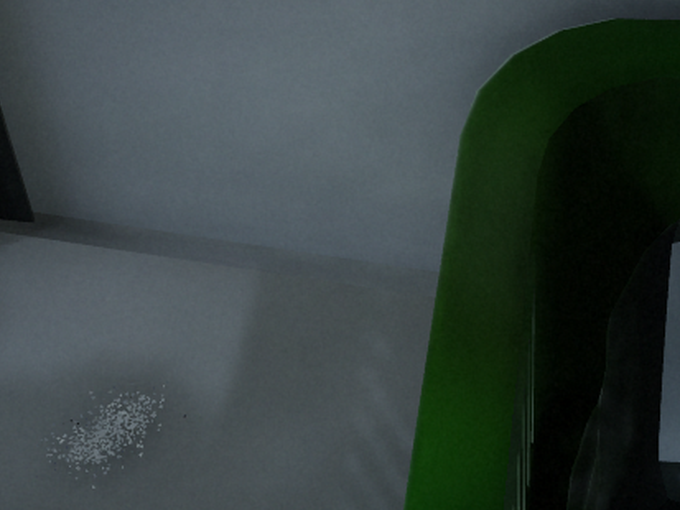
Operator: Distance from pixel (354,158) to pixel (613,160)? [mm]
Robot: 68
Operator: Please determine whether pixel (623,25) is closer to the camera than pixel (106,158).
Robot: yes
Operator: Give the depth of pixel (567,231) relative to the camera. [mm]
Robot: 231
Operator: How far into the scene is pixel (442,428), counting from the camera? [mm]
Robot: 171
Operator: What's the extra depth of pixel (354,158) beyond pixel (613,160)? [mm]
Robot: 50
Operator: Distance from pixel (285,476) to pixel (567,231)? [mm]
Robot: 84
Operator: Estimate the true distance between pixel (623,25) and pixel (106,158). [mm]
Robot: 127
